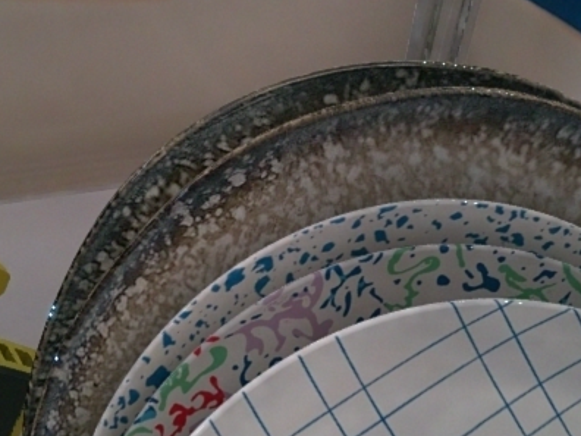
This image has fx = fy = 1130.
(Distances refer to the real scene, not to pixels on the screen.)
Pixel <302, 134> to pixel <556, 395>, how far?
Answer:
~11.5 centimetres
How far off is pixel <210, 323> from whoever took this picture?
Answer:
~36.8 centimetres
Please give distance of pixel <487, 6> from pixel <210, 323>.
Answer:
~61.0 centimetres
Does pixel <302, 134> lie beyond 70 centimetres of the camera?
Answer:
Nope
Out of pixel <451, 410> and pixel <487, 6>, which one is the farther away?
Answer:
Pixel <487, 6>
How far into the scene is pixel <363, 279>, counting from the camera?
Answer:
~37.1 centimetres
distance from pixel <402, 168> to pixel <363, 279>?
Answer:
~4.4 centimetres
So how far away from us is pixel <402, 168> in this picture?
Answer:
~38.9 centimetres
